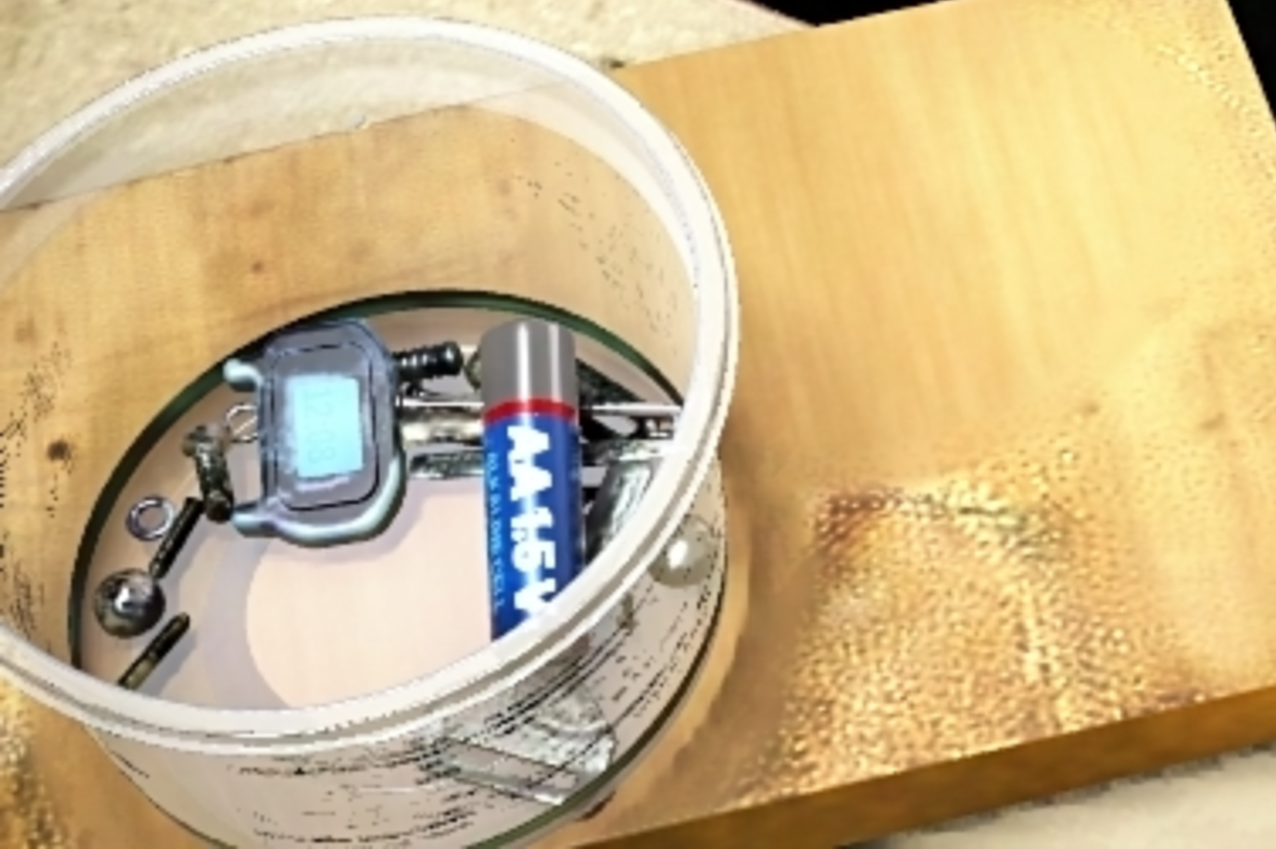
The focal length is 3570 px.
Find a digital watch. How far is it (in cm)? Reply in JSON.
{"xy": [309, 485], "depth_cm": 52.5}
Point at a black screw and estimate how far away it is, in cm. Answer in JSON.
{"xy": [418, 370], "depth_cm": 54.0}
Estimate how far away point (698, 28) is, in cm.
60.7
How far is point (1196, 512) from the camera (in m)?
0.518
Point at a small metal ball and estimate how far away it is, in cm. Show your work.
Pixel: (116, 607)
Edges: (103, 628), (153, 578)
Size in the image = √((153 - 103)² + (628 - 578)²) = 71 px
Real size ≈ 1.0 cm
Depth = focal length · real size / size in the image = 3570 · 1.0 / 71 = 50.3 cm
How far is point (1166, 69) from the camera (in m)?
0.568
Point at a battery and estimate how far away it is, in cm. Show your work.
Pixel: (550, 539)
Edges: (484, 481), (581, 477)
Size in the image = √((581 - 484)² + (481 - 477)²) = 97 px
Real size ≈ 1.4 cm
Depth = focal length · real size / size in the image = 3570 · 1.4 / 97 = 51.5 cm
